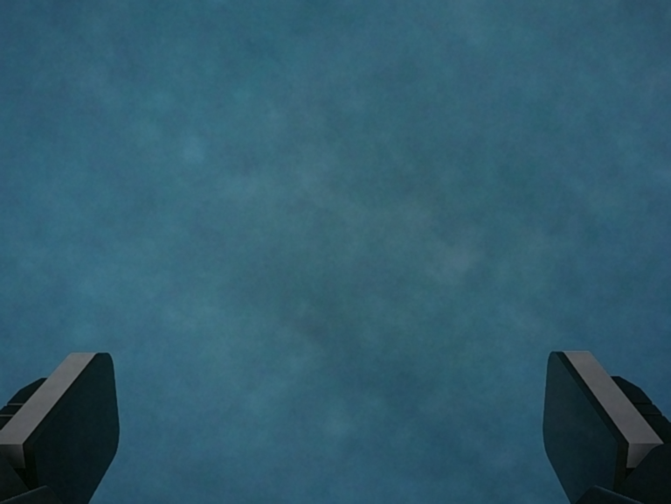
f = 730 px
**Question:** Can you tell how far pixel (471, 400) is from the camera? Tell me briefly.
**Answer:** Approximately 28.0 centimeters.

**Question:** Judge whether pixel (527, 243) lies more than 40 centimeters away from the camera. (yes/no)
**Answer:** no

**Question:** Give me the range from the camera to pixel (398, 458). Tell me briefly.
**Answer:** Around 28.2 centimeters.

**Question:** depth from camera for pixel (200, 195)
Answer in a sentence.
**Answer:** Pixel (200, 195) sits about 26.8 centimeters away.

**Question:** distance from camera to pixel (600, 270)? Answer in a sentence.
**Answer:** Pixel (600, 270) sits about 27.5 centimeters away.

